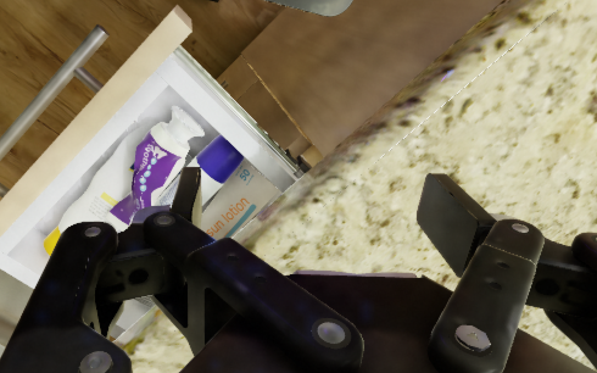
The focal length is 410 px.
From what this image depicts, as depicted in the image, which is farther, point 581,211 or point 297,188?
point 581,211

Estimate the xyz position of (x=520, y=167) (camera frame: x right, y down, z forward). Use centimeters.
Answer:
(15.5, -1.4, 32.1)

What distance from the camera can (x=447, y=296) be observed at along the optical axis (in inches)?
3.87

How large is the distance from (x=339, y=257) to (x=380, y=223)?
40mm

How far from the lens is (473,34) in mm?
291

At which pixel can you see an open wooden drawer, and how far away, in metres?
(81,145), 0.273 metres

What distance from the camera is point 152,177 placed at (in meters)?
0.35

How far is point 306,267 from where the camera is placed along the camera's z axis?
0.32m

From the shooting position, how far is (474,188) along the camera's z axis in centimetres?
32.0

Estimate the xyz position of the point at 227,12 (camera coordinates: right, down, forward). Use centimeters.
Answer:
(-17.9, -42.6, 97.8)

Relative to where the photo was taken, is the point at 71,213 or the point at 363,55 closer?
the point at 71,213

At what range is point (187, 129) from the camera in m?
0.34

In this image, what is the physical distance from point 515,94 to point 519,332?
0.24 meters

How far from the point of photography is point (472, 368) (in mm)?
75

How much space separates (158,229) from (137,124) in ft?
0.94

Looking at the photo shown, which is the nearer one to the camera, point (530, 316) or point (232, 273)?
point (232, 273)

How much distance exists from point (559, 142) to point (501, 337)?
28.4 cm

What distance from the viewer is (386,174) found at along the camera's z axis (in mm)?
297
